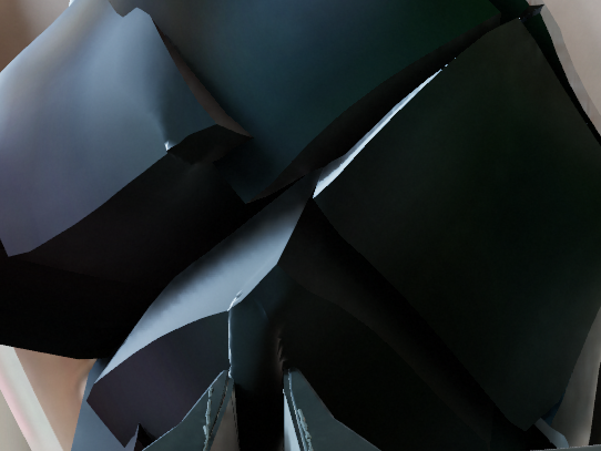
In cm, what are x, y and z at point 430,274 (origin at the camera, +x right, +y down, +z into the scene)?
(3.0, 1.1, 16.3)

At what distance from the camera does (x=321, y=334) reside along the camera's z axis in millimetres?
152

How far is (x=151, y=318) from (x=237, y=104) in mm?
62

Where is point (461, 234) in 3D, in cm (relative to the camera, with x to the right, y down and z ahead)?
(4.0, 0.2, 17.2)

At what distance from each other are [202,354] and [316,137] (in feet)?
0.18

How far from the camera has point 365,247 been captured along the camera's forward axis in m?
0.15

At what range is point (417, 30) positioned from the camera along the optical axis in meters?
0.18

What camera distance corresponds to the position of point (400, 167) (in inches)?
6.08

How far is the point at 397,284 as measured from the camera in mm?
158

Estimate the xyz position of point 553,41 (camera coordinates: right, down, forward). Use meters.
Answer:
(0.076, -0.057, 0.202)

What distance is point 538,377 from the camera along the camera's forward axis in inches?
7.06

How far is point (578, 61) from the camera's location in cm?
29.8

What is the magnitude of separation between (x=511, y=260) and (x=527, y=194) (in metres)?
0.02

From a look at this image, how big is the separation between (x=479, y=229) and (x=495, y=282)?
0.045ft

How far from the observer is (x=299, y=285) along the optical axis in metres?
0.14

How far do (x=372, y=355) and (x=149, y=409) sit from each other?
0.06 metres

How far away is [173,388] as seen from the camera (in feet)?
0.54

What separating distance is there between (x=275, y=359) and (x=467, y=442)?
0.234 feet
